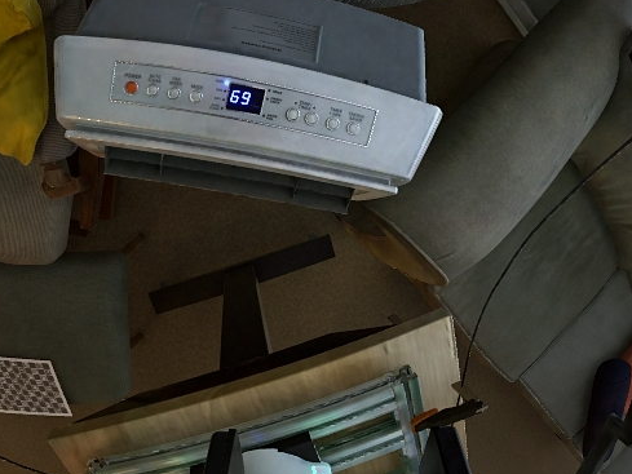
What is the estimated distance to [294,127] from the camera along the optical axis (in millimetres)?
457

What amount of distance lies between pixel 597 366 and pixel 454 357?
1079mm

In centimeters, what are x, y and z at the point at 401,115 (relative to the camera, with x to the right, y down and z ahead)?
(10.3, -14.7, 47.1)

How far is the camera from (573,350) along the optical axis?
3.778 feet

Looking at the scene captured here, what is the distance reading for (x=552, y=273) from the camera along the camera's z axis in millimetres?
1052

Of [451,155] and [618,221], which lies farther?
[618,221]

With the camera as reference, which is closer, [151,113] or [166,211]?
[151,113]

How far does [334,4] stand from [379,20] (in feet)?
0.208

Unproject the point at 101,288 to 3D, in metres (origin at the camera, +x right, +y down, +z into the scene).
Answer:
(-0.506, 0.119, 0.864)

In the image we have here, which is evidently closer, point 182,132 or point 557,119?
point 182,132

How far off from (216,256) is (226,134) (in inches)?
35.46

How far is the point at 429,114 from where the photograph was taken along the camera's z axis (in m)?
0.475

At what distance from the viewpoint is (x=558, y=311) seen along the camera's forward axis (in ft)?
3.607

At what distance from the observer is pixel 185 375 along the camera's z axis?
1366 mm

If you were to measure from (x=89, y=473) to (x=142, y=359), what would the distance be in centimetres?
93.0

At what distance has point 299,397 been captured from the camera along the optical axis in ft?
1.711

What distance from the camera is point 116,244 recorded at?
1.225m
